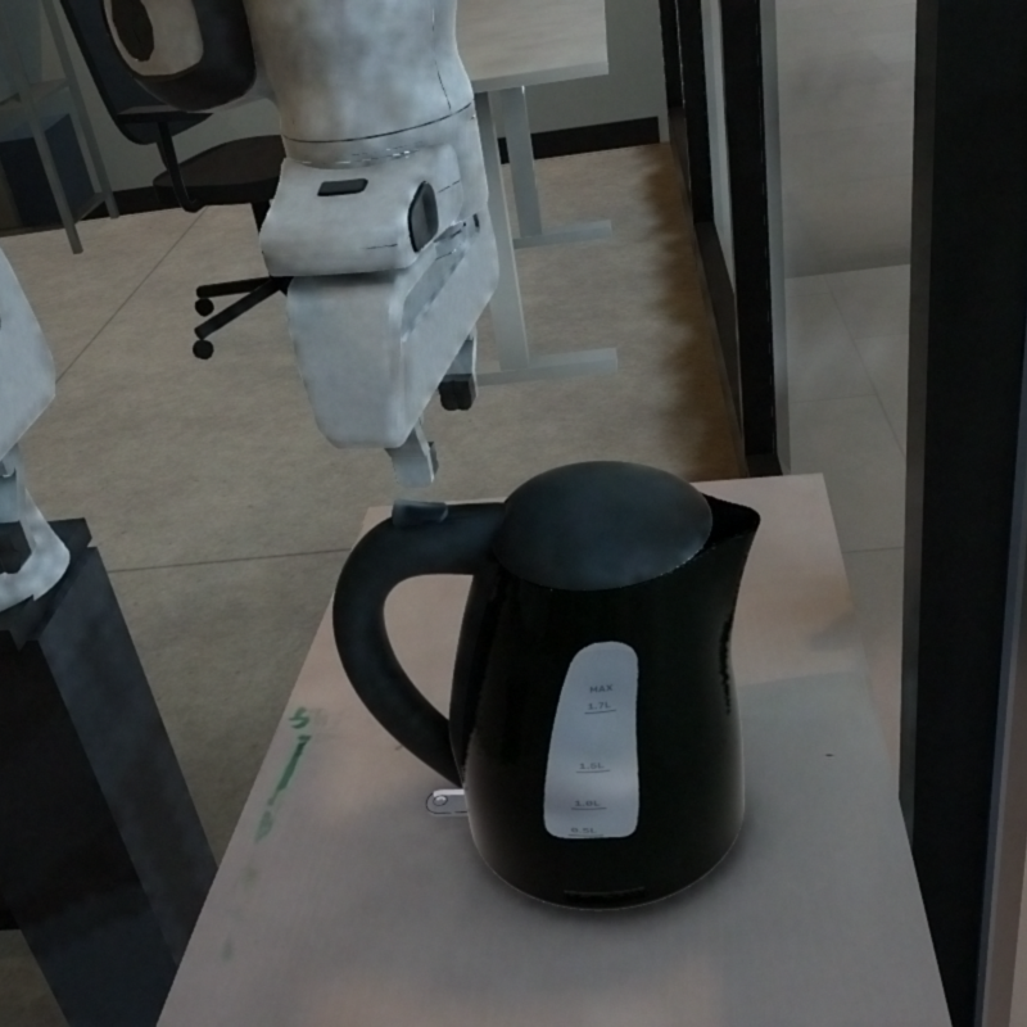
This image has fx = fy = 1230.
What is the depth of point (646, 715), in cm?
60.1
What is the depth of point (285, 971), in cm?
66.9
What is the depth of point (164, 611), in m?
2.380
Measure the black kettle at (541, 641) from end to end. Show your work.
Physical span ≈ 23.5 cm
Edge pixels: (527, 895), (552, 468)
Span in the image = √((552 − 527)² + (895 − 468)²) = 428 px
